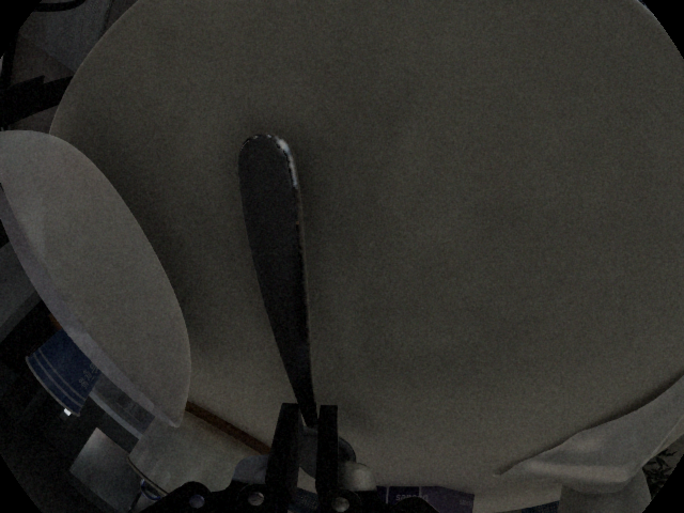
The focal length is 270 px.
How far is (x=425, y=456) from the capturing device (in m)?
0.16

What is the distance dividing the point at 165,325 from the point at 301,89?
84mm

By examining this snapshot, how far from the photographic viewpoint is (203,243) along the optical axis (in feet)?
0.30

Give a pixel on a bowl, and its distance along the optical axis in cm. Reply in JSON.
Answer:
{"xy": [89, 249], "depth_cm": 5.1}

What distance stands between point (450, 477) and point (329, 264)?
0.27 m

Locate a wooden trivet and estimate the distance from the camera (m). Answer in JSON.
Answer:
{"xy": [238, 432], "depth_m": 0.264}

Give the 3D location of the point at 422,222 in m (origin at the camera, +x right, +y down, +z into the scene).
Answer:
(0.020, -0.008, 0.065)

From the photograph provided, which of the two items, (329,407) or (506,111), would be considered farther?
(329,407)

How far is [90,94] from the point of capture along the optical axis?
0.220ft

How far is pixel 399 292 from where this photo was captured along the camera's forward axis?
7.9 centimetres

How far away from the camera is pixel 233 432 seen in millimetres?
261

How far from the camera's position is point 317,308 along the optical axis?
93 mm

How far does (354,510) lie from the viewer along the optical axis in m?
0.05

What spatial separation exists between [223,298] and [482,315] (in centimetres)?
10.0

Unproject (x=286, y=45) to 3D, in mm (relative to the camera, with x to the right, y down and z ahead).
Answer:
(-13, -48, 48)

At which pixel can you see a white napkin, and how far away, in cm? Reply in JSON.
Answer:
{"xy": [555, 467], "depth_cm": 12.0}

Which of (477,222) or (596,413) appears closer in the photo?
(477,222)

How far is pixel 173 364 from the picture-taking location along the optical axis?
79mm

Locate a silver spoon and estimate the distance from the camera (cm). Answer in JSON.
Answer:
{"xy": [283, 289], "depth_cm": 6.2}

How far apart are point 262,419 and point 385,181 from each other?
9.11 inches

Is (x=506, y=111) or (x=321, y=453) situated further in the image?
(x=321, y=453)
